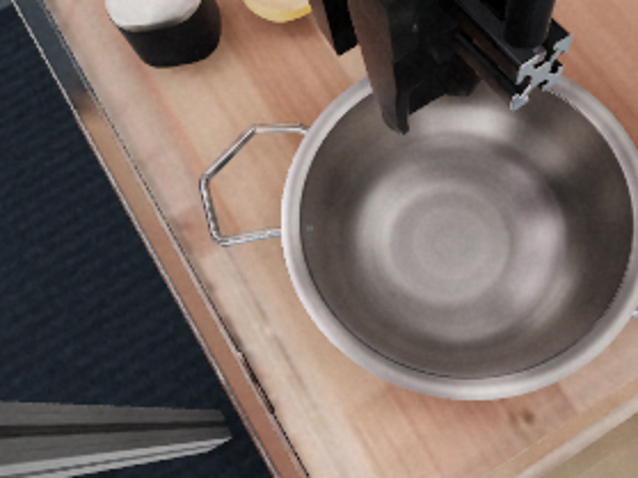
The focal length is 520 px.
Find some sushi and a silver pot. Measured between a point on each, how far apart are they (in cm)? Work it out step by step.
Sushi: pixel (142, 5), depth ≈ 16.8 cm
Silver pot: pixel (463, 309), depth ≈ 15.5 cm
Offset in the image plane ≈ 14.1 cm
Depth offset = 16.8 - 15.5 = 1.3 cm
Total distance = √(offset in the image plane² + depth offset²) = √(14.1² + 1.3²) = 14.2 cm
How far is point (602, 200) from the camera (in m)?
0.143
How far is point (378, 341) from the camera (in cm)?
14.3
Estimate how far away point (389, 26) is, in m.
0.087
